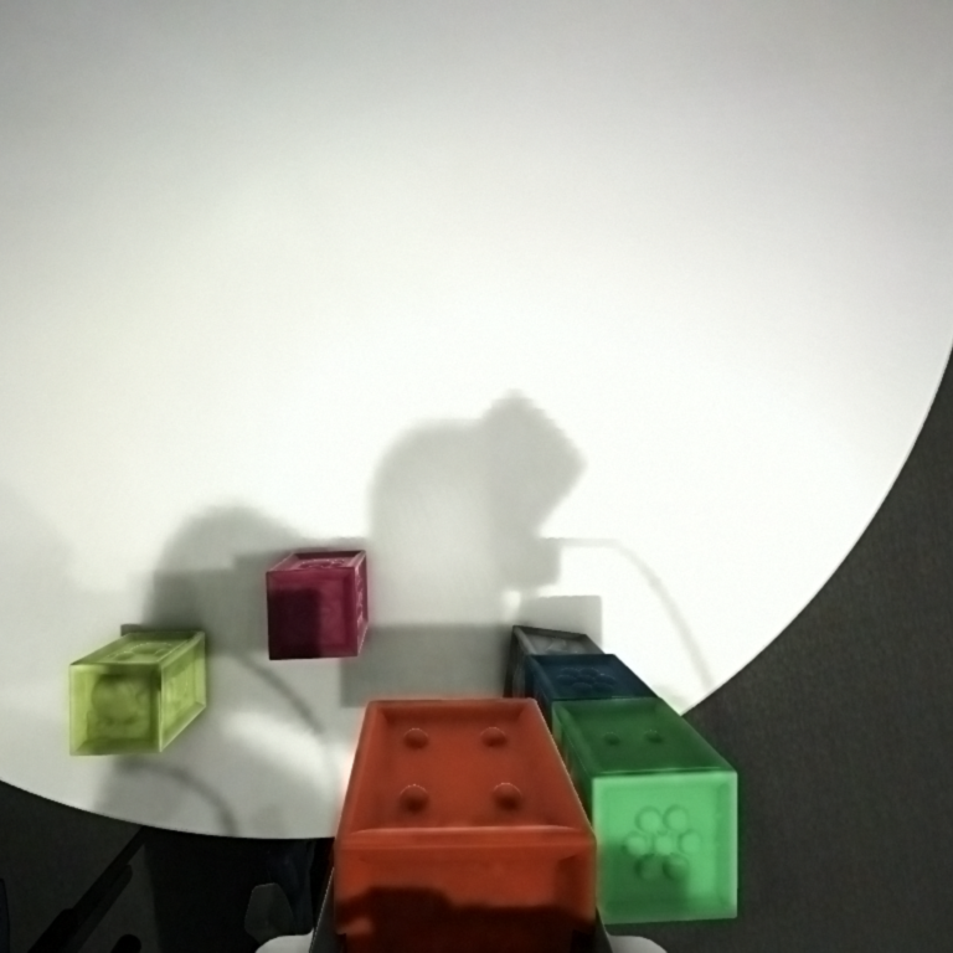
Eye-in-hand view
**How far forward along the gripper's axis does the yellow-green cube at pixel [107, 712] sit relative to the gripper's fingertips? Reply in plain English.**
About 0.14 m along the axis.

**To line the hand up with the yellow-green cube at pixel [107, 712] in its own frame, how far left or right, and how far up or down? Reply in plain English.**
The in-plane displacement from the gripper axis to the yellow-green cube at pixel [107, 712] amounts to 0.20 m to the left and 0.04 m down.

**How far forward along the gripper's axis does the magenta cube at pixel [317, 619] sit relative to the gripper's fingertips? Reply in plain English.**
About 0.15 m along the axis.

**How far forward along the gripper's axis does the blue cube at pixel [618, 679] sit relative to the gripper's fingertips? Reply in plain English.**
About 0.12 m along the axis.

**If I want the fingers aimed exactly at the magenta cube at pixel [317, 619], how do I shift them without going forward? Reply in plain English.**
Move 0.08 m to the left and 0.02 m up.

